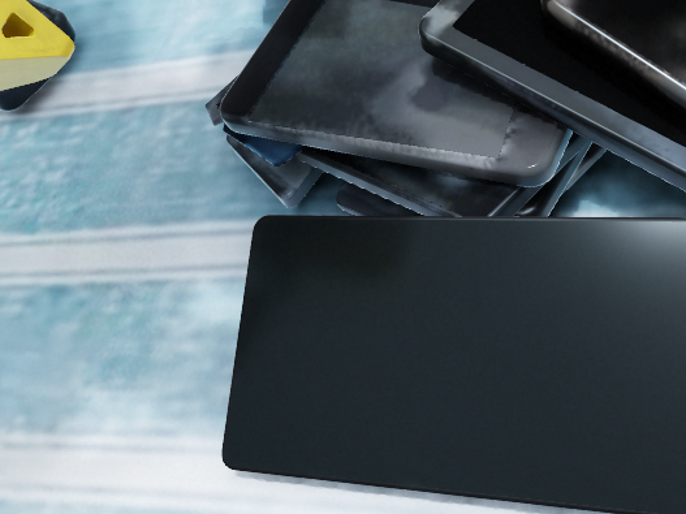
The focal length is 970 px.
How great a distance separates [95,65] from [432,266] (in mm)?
193

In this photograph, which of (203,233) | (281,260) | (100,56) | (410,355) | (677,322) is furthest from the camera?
(100,56)

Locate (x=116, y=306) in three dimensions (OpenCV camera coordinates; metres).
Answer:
(-0.075, 0.016, 0.323)

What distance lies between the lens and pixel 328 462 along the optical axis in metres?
0.261

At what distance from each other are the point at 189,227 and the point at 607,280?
14.8cm

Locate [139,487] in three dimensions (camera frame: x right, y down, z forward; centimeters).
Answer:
(-6.0, 6.8, 28.6)

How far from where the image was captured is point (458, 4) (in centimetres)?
26.9

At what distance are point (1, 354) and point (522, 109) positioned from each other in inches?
7.51

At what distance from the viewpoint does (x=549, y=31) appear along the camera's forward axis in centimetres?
26.0

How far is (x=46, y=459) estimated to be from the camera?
0.301m

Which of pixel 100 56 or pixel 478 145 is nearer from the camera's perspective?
pixel 478 145

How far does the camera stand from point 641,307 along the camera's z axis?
0.239m

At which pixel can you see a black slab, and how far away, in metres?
(444, 337), 0.256 metres

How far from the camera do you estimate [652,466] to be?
23.0 cm

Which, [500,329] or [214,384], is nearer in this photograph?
[500,329]

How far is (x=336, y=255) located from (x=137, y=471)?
8.9cm

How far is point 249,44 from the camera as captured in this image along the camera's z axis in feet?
1.196

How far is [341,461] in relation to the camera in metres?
0.260
